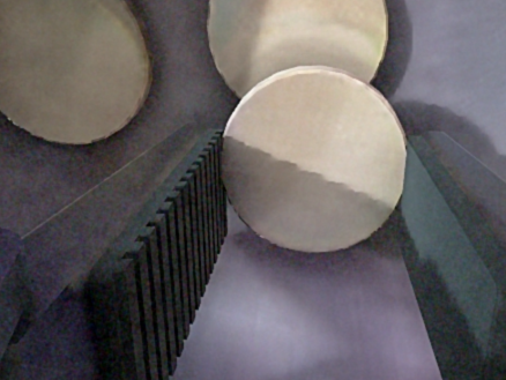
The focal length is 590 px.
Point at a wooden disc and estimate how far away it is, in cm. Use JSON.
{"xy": [287, 161], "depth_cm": 10.8}
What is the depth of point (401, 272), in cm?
13.3
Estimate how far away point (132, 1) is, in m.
0.12
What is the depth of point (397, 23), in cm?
11.8
